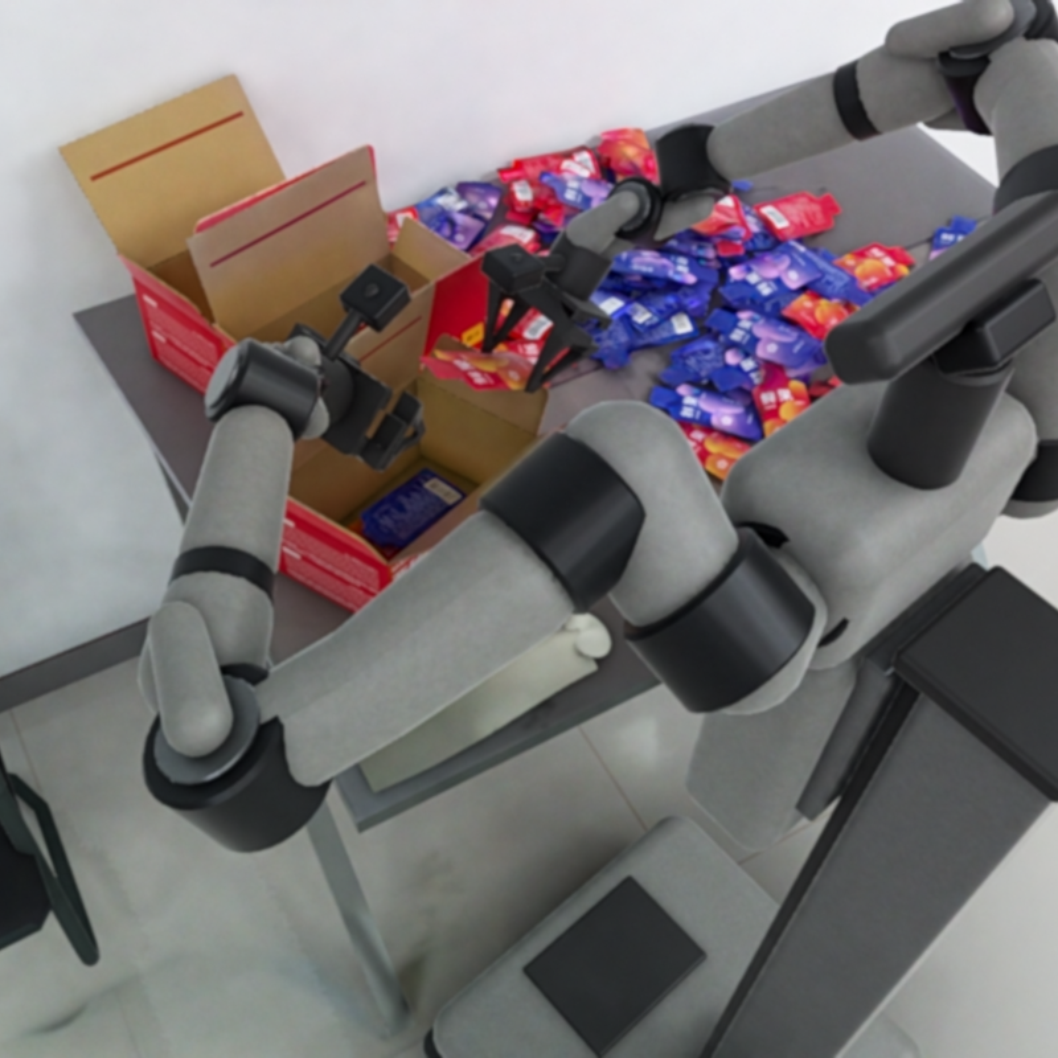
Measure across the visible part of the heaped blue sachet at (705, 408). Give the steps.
Real size ≈ 13.4 cm
Opposite edges: (652, 395), (761, 422)
Size in the image = sqrt((761 - 652)^2 + (422 - 395)^2) = 112 px
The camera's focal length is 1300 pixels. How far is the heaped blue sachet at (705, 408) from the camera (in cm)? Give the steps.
Depth = focal length * real size / size in the image = 1300 * 13.4 / 112 = 155.5 cm
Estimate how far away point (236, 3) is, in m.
1.426
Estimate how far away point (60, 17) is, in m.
1.337
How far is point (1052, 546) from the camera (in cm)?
242.7
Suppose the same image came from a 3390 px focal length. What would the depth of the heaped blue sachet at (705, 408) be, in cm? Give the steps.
Depth = focal length * real size / size in the image = 3390 * 13.4 / 112 = 405.6 cm
